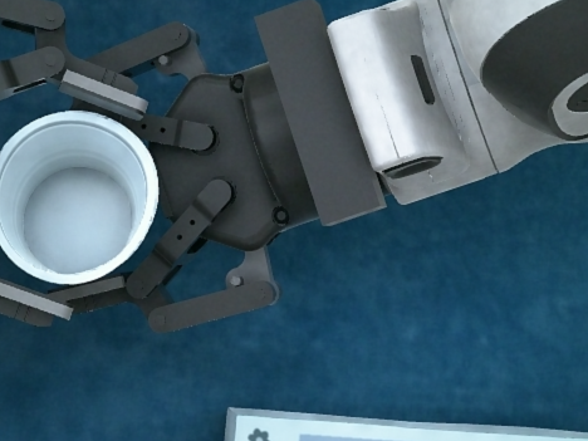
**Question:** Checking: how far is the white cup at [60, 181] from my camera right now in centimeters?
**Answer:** 76.3 centimetres.

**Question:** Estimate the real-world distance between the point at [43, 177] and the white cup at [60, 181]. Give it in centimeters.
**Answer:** 0.9 centimetres.

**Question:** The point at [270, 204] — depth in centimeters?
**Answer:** 72.3 centimetres.

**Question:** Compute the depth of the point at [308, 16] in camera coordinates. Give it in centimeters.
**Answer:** 65.4 centimetres.

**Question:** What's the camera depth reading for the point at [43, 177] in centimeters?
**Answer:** 75.9 centimetres.

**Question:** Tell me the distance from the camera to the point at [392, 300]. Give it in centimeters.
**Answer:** 85.9 centimetres.

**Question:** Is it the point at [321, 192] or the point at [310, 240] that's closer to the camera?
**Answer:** The point at [321, 192].

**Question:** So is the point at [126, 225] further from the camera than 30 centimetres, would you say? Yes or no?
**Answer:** Yes.

